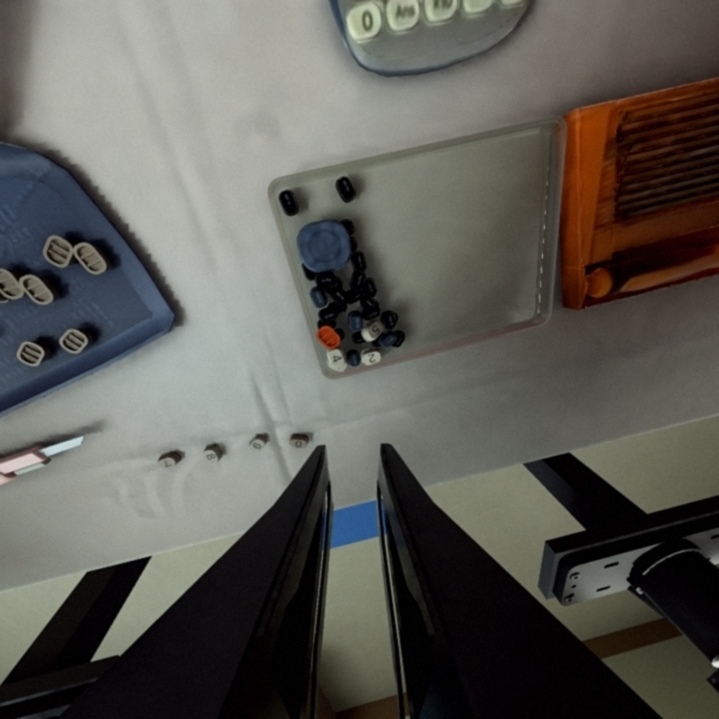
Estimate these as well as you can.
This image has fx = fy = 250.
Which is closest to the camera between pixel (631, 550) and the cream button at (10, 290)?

Going with the cream button at (10, 290).

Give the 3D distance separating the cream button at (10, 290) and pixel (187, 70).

About 11.1 cm, straight-line.

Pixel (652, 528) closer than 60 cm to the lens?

Yes.

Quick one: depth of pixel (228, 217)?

It's roughly 10.7 cm from the lens.

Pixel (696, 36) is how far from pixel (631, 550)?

~35.4 cm

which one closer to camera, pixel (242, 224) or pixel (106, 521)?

Pixel (242, 224) is in front.

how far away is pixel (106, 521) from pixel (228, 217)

About 19.8 cm apart.

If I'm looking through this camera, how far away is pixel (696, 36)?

About 10.5 cm from the camera.

